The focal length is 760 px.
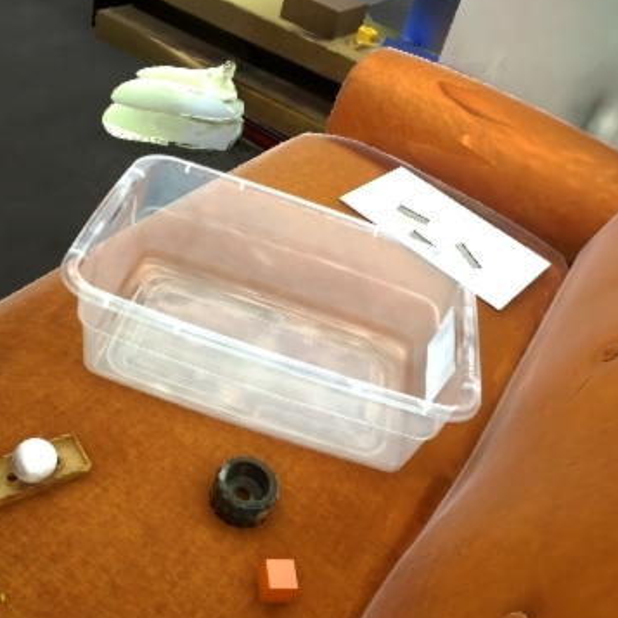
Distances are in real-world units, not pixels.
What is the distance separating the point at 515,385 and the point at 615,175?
54.6 centimetres

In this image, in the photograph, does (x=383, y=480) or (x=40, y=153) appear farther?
(x=40, y=153)

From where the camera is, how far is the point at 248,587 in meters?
0.650

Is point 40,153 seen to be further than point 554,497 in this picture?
Yes

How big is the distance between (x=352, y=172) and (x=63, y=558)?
0.808m

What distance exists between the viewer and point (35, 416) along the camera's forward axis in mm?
711

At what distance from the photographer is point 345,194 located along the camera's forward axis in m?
1.184

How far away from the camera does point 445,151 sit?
52.17 inches

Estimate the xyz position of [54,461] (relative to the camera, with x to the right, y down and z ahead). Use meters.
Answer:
(-0.216, 0.129, 0.649)

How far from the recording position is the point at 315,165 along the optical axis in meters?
1.244

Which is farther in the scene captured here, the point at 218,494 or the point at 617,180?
the point at 617,180

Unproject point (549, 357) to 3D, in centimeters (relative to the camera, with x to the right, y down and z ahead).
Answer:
(25.9, 5.2, 82.2)

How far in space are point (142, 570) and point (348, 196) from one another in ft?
2.309

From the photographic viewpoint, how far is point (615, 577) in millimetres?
425

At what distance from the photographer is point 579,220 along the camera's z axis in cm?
126.4

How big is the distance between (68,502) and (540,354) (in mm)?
538

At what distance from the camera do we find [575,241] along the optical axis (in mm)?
1270
